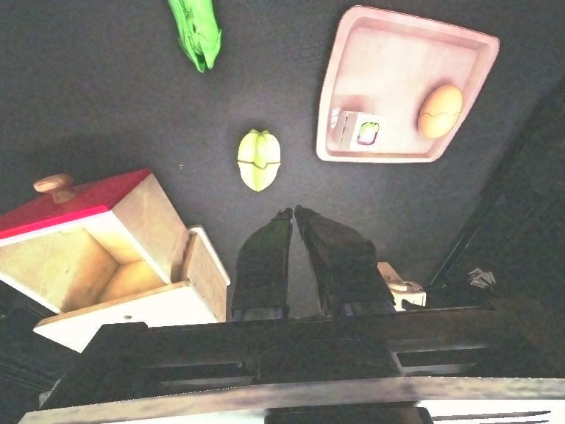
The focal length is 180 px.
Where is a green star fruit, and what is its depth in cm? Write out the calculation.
Pixel: (267, 146)
Opposite edges: (239, 147), (280, 150)
Size in pixels = sqrt((280 - 239)^2 + (150 - 147)^2) = 41 px
Real size: about 4.6 cm
Distance = focal length * real size / size in pixels = 180 * 4.6 / 41 = 20.2 cm
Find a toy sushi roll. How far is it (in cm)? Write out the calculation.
Pixel: (371, 128)
Opposite edges: (345, 127), (380, 136)
Size in pixels = sqrt((380 - 345)^2 + (136 - 127)^2) = 36 px
Real size: about 4.2 cm
Distance = focal length * real size / size in pixels = 180 * 4.2 / 36 = 21.0 cm
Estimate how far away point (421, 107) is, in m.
0.25
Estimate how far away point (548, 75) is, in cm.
26.8
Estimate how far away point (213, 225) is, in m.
0.29
